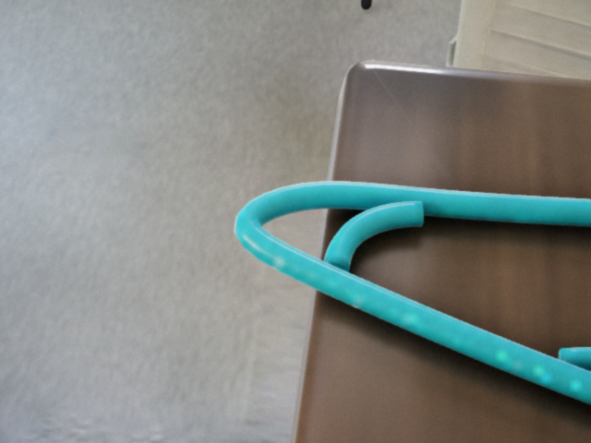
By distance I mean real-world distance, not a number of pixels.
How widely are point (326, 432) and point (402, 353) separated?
0.114 ft

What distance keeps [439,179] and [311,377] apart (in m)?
0.089

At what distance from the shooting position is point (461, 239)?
0.400 m

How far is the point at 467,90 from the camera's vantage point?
449mm

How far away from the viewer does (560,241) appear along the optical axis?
0.400 metres

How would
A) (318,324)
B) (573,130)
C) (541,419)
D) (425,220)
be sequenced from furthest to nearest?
(573,130) → (425,220) → (318,324) → (541,419)

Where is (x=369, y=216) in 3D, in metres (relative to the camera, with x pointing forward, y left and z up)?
(0.394, -0.023, 0.002)

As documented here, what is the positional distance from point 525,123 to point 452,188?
0.139 feet

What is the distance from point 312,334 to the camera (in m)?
0.375

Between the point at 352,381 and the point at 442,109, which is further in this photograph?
the point at 442,109

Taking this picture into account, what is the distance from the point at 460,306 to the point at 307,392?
0.054 metres

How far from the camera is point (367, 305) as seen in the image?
0.372m

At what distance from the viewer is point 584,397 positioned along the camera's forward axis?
1.153 ft

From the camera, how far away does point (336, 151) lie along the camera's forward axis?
0.430m

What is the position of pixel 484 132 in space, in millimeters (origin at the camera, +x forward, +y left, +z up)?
(434, -63, 30)

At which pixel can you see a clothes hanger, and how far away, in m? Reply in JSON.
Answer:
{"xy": [566, 380], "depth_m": 0.352}

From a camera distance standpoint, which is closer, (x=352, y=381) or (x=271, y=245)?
(x=352, y=381)

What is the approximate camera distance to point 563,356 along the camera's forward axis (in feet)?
1.176
